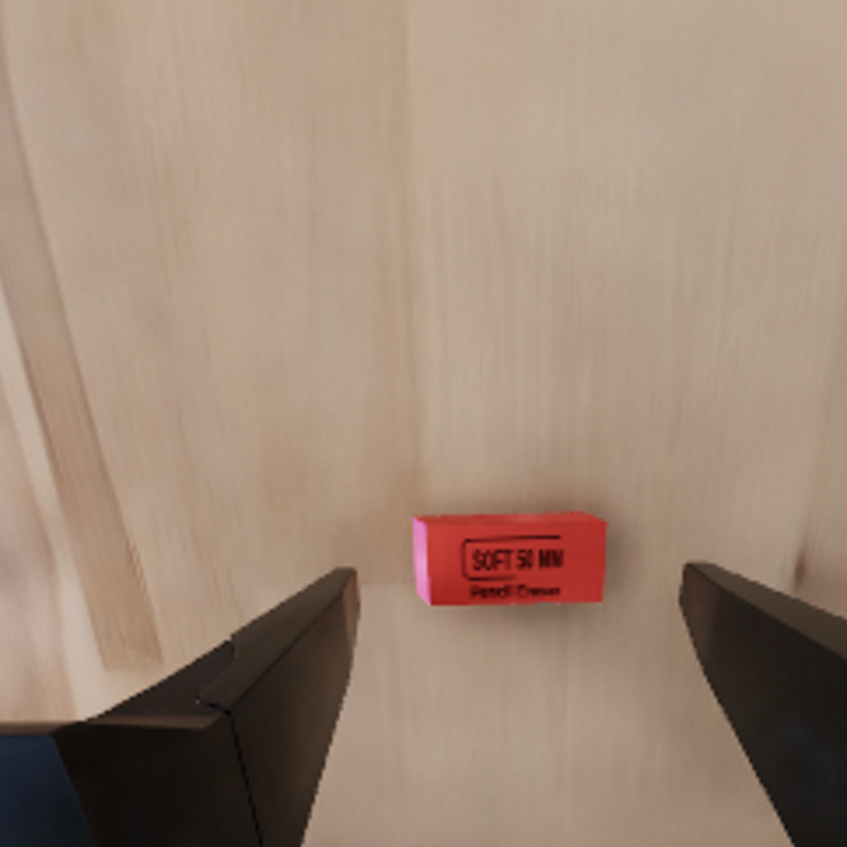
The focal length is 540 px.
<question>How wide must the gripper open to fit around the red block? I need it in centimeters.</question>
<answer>about 2.2 cm</answer>
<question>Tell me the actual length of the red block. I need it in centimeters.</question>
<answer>about 4.3 cm</answer>
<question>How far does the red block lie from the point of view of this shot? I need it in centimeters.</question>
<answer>about 12.4 cm</answer>
